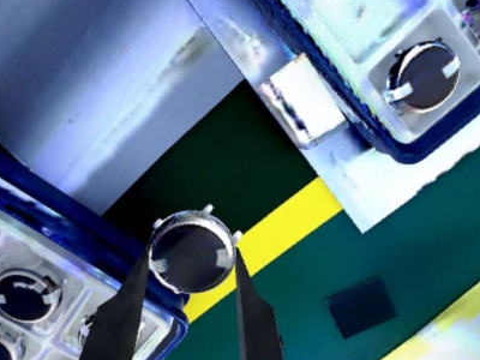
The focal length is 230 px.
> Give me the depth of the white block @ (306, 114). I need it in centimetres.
~15.7 centimetres
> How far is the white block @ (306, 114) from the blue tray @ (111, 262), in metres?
~0.171 metres
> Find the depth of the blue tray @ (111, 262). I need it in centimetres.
~16.2 centimetres
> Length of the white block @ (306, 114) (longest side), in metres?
~0.058 metres
